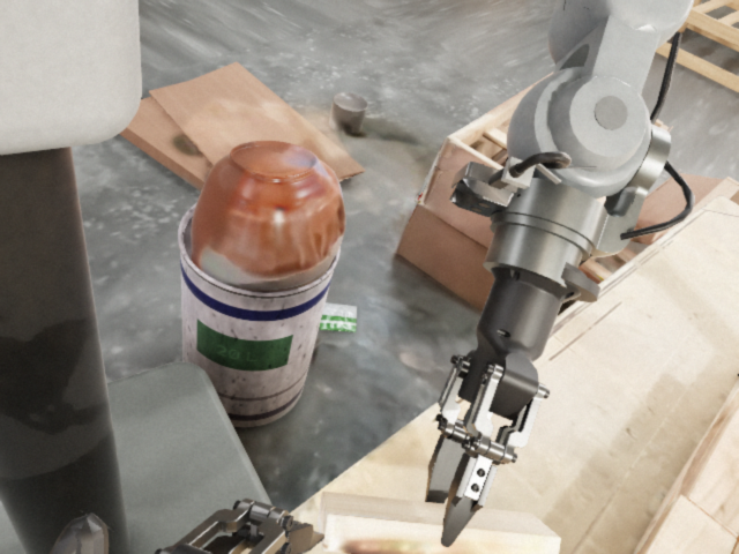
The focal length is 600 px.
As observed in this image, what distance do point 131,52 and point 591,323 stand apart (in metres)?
0.583

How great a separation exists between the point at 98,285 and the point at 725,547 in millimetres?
1498

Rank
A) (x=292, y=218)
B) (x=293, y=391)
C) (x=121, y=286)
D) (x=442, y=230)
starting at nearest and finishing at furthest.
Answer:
(x=292, y=218), (x=293, y=391), (x=121, y=286), (x=442, y=230)

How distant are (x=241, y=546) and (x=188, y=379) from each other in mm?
906

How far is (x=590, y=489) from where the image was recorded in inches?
21.99

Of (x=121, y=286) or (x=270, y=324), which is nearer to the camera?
(x=270, y=324)

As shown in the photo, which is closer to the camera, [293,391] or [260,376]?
[260,376]

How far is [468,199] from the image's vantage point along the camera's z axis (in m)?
0.442

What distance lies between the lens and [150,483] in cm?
98.1

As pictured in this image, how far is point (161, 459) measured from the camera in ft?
3.322

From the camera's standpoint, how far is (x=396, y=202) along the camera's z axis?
213.1 cm

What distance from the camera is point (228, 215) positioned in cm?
100.2

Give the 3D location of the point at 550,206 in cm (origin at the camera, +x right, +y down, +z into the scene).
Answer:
(11.7, -4.6, 38.9)

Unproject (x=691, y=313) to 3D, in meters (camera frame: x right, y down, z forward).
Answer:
(0.419, 0.047, 0.781)

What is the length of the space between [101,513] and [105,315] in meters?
0.885

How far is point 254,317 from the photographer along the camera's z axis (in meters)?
1.106

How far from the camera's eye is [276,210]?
3.237 ft

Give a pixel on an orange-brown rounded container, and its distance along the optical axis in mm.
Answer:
(243, 214), 989 mm
